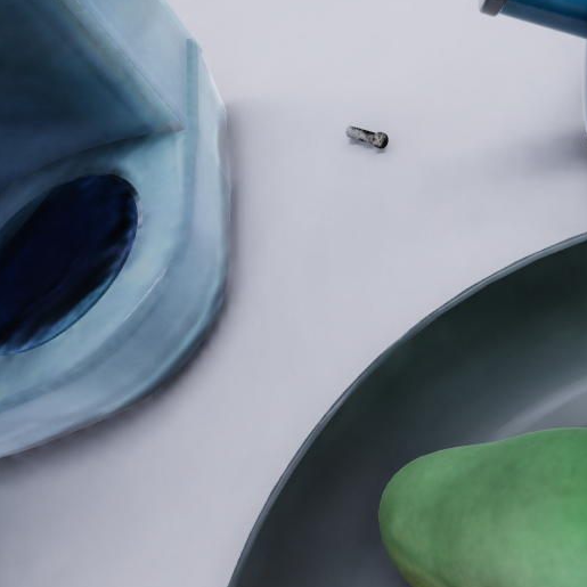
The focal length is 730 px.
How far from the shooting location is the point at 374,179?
0.298 meters

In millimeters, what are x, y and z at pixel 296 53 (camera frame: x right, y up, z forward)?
(5, 118, 374)

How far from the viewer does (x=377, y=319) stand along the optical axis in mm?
259

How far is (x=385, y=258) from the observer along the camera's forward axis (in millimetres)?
272

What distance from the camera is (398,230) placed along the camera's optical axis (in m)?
0.277

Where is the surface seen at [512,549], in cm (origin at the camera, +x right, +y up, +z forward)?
(4.2, -4.9, 13.1)

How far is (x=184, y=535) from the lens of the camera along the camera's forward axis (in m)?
0.249

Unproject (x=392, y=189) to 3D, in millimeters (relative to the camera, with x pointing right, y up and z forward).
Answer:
(41, 40, 290)

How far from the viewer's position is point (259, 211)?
322 millimetres

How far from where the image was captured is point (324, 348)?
0.264m

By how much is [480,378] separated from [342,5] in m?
0.240

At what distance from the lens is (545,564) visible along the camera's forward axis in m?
0.126

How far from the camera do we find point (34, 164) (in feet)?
1.108
